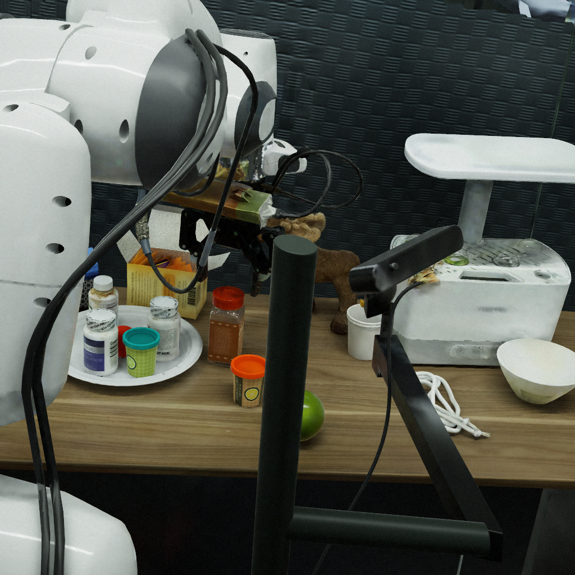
Please tell me the depth of the orange lid tub at 242,386 as seen from the camera. [metres] Return JSON.
Answer: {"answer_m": 1.2}
What depth does the camera see the white rope at 436,379 at, in metres? Return JSON.
Answer: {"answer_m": 1.3}
How far away from the viewer does the orange lid spice jar at 229,333 sit, in metres? Return JSON.
Answer: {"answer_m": 1.3}
Taking 2.3 metres as the threshold, is the white bottle at 100,358 beyond it from the camera? Return JSON.
Answer: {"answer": false}
Guess how far the spot at 110,320 is from the lens. [metres] Return JSON.
Answer: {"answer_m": 1.2}
